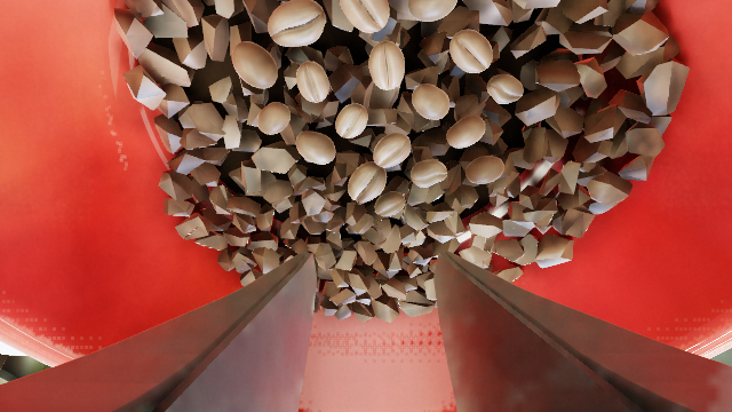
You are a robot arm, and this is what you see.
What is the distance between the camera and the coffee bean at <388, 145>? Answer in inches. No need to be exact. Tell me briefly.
4 inches or so.
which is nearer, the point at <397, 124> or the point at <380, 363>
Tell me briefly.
Closer: the point at <397, 124>
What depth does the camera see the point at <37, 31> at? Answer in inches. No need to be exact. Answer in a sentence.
It's 3 inches away.
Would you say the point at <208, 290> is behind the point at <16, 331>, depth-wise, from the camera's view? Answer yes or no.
Yes
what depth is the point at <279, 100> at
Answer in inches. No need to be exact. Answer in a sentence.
The depth is 4 inches.
